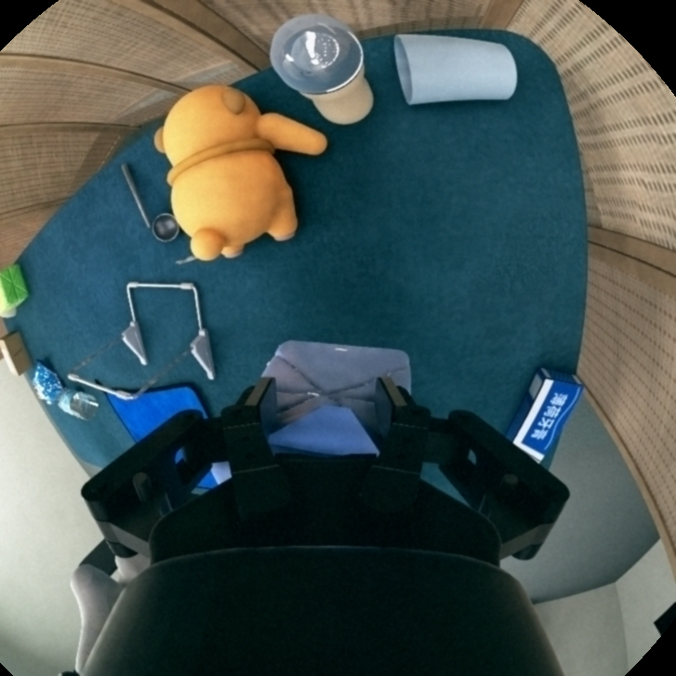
From the camera's perspective on the wrist, up or down to point at the yellow plush toy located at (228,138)?
1. up
2. down
1. up
Which ways, and how much each, should the gripper shift so its fingertips land on the light blue cup?
1. 0.134 metres right, then 0.246 metres down, then 0.059 metres forward
2. 0.134 metres left, then 0.246 metres up, then 0.059 metres forward
3. 0.134 metres right, then 0.246 metres up, then 0.059 metres forward
4. 0.134 metres left, then 0.246 metres down, then 0.059 metres forward
3. 0.134 metres right, then 0.246 metres up, then 0.059 metres forward
In 3D, how far are the fingertips from the beige bottle?
1. 0.034 metres
2. 0.062 metres
3. 0.112 metres
4. 0.202 metres
4. 0.202 metres
the depth at the yellow plush toy?
1. 0.074 metres
2. 0.123 metres
3. 0.202 metres
3. 0.202 metres
What about the wire stand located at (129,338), within 0.29 metres of the jaw tips?
1. Yes
2. No
2. No
Would the gripper have to move left or right to meet the yellow plush toy?
1. left
2. right
1. left
